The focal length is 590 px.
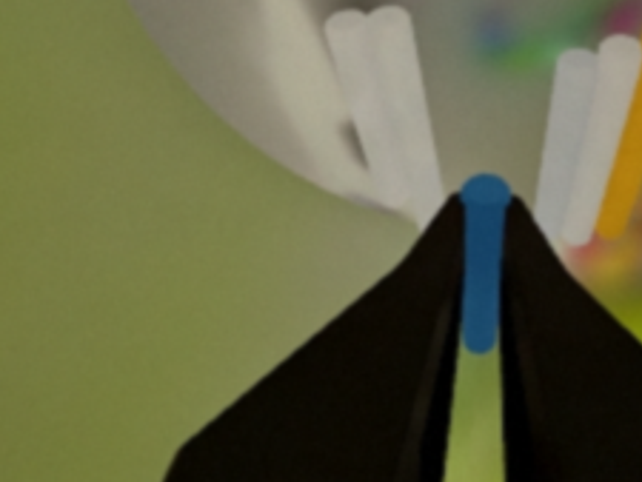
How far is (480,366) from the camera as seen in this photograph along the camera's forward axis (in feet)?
0.474

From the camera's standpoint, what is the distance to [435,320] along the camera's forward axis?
0.230 ft

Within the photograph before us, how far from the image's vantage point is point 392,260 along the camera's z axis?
0.536 feet

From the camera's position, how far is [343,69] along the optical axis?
12.6cm

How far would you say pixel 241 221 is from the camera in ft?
0.500

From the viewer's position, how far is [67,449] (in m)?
0.117

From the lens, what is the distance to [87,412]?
0.120m

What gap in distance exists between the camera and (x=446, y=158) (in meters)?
0.149

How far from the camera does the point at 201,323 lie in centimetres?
13.8
